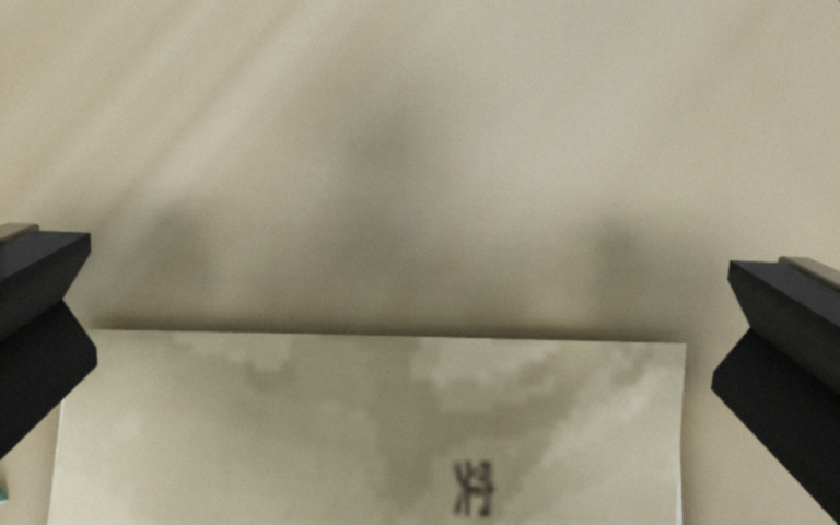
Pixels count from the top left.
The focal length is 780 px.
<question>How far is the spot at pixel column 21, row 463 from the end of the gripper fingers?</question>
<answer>112 mm.</answer>
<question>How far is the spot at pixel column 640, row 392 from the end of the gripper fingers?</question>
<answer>67 mm.</answer>
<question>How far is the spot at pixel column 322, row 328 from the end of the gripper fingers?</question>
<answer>61 mm.</answer>
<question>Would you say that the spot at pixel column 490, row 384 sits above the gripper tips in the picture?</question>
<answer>No.</answer>
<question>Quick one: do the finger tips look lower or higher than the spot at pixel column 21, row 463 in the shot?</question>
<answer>Higher.</answer>
